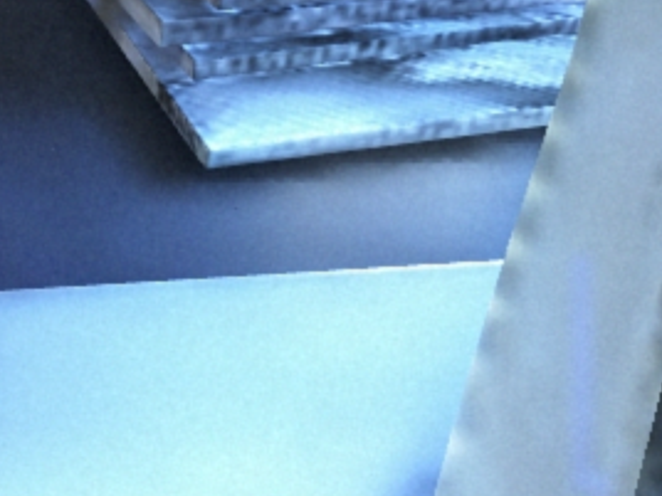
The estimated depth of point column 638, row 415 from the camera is 9 cm.
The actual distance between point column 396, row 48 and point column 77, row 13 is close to 7 cm.
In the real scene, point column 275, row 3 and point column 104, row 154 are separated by 4 cm, point to point.
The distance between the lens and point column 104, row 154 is 18 cm.
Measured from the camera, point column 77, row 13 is 23 cm away.
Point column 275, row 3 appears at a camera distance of 20 cm.
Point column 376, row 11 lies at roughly 21 cm from the camera.
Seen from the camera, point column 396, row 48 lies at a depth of 21 cm.
